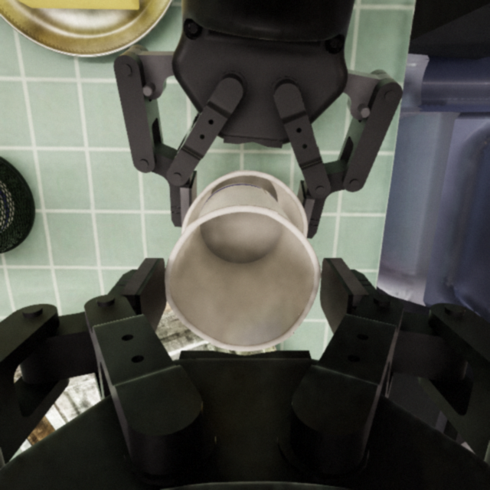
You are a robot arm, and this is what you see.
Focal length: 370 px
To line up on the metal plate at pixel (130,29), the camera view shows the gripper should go up.
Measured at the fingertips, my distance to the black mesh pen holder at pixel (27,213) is 215 millimeters.
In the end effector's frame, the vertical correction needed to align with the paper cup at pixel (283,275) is 15 millimeters down.
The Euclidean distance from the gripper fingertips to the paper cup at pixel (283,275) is 49 millimeters.
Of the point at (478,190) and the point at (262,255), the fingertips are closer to the point at (262,255).
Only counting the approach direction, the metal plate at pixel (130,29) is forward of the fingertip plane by 139 millimeters.
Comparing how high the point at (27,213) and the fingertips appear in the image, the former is higher.
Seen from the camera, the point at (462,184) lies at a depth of 437 millimeters.
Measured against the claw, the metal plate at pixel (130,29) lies left.
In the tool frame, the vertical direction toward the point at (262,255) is down.
